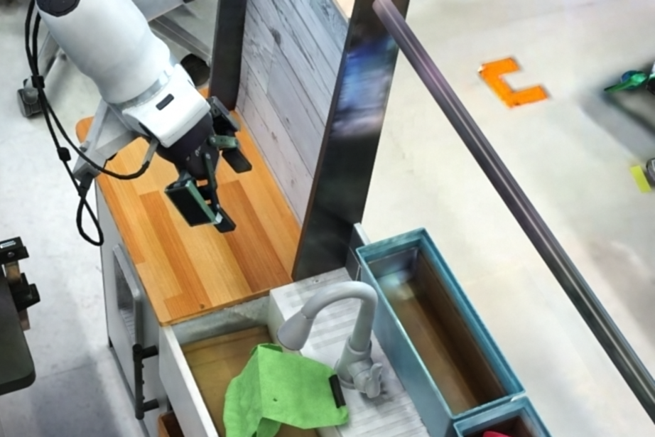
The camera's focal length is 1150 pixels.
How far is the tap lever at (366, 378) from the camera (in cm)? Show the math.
True size ≈ 3.6 cm
Endpoints: (353, 378), (381, 380)
Size in the image = √((381 − 353)² + (380 − 378)²) = 28 px
Distance from the camera = focal length × true size / size in the image = 1150 × 3.6 / 28 = 147.9 cm
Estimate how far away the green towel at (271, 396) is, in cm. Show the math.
True size ≈ 16.3 cm
Endpoints: (223, 418), (333, 370)
Size in the image = √((333 − 223)² + (418 − 370)²) = 120 px
Distance from the camera = focal length × true size / size in the image = 1150 × 16.3 / 120 = 156.2 cm
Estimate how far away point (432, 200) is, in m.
2.48
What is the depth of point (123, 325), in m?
1.88
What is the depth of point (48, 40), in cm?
252.0
